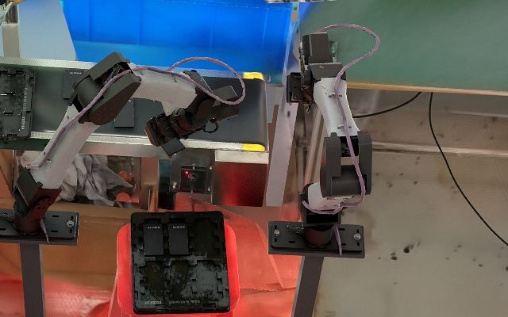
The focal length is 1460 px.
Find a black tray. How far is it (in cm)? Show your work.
Position in the image: (197, 288)
Endpoints: (131, 262), (226, 259)
Size in pixels = sqrt((226 - 131)^2 + (262 - 259)^2) = 95 px
Real size ≈ 22.1 cm
Depth = focal length * real size / size in pixels = 1460 * 22.1 / 95 = 339.6 cm
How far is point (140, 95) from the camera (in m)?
2.951
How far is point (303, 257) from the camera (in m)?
3.220
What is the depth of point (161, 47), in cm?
363.2
